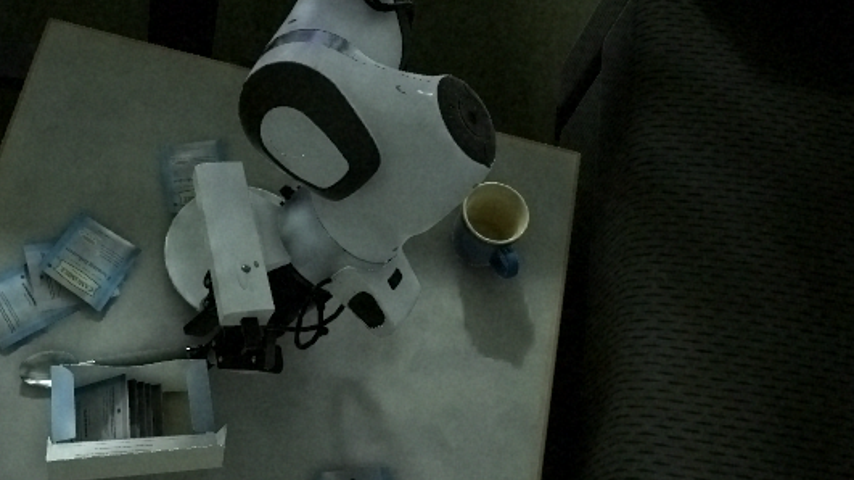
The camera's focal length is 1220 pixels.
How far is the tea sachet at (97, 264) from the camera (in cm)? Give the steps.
True span ≈ 6.7 cm
Edge pixels: (61, 238), (120, 281)
Span in pixels = √((120 − 61)² + (281 − 238)²) = 73 px
Depth = focal length × true span ÷ span in pixels = 1220 × 6.7 ÷ 73 = 112.0 cm
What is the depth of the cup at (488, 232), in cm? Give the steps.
True span ≈ 7.9 cm
Edge pixels: (482, 265), (499, 183)
Span in pixels = √((499 − 482)² + (265 − 183)²) = 84 px
Depth = focal length × true span ÷ span in pixels = 1220 × 7.9 ÷ 84 = 114.7 cm
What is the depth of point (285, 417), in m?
1.085
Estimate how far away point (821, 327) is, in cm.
117.7
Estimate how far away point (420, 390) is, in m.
1.111
